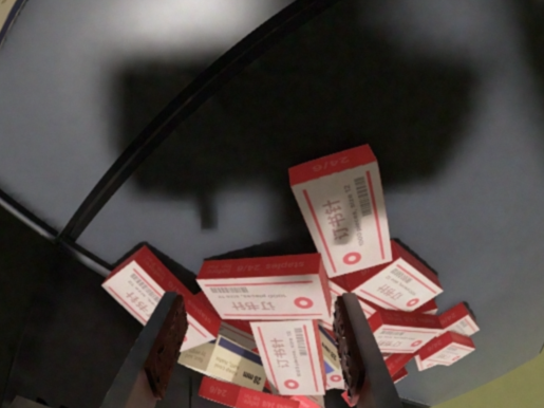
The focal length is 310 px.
<question>Tell me if the red-white box at <288, 346> is nearer to the camera than 10 centimeters. (Y/N)</question>
<answer>N</answer>
<question>Which of point <289, 195> and point <220, 28> is at the front, depth-wise?</question>
<answer>point <220, 28></answer>
<question>How far is point <268, 111> from me, looking through this camera?</question>
<answer>~12.1 centimeters</answer>
<question>Give me the depth of point <48, 180>.</question>
<answer>~12.9 centimeters</answer>
<question>Is point <180, 224> at a shallower depth than point <23, 23>? (Y/N)</question>
<answer>N</answer>
<question>What is the depth value of point <511, 172>?</question>
<answer>~14.5 centimeters</answer>
